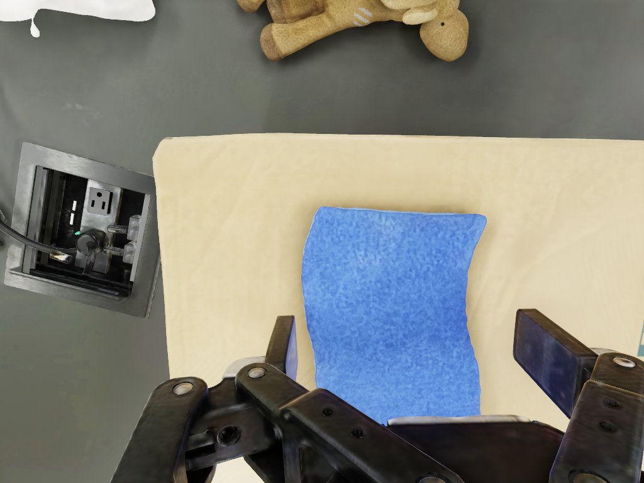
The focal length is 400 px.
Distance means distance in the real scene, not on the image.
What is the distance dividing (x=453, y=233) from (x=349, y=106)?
0.944ft

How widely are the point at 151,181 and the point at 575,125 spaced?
1.477ft

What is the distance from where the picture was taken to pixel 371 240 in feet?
0.51

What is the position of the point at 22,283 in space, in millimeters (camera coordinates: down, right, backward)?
(48, -336, -445)

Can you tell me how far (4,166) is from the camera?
1.375 feet

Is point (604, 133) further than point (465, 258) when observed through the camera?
Yes

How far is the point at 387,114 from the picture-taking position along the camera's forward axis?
0.41 metres

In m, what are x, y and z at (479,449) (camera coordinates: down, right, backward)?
(0.044, 0.033, -0.083)

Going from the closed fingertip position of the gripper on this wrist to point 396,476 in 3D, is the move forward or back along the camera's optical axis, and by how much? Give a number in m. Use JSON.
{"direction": "back", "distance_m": 0.099}

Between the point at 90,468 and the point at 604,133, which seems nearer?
the point at 604,133

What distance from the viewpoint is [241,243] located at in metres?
0.17

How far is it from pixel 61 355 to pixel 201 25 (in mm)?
401

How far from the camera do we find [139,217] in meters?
0.45

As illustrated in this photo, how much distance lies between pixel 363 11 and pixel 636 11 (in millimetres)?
278

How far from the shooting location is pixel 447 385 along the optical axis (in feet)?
0.55

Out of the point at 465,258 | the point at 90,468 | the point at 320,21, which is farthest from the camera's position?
the point at 90,468

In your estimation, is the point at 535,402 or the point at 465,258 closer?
the point at 465,258

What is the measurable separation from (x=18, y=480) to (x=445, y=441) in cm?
64.1

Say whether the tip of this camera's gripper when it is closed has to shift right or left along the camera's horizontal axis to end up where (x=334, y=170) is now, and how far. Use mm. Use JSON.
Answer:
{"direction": "left", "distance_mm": 27}

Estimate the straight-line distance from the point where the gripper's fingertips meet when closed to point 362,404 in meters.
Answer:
0.04

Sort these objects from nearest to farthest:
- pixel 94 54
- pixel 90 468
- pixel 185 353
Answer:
pixel 185 353 < pixel 94 54 < pixel 90 468

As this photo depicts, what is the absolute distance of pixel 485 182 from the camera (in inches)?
6.57

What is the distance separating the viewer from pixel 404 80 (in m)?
0.41

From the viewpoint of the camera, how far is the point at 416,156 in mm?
164

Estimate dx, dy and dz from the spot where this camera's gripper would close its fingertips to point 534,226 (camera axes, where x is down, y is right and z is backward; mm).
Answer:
(-39, 59, -4)

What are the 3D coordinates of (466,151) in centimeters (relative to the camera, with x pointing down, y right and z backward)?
(-3.7, 6.0, -16.4)

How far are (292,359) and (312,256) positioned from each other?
0.04 metres
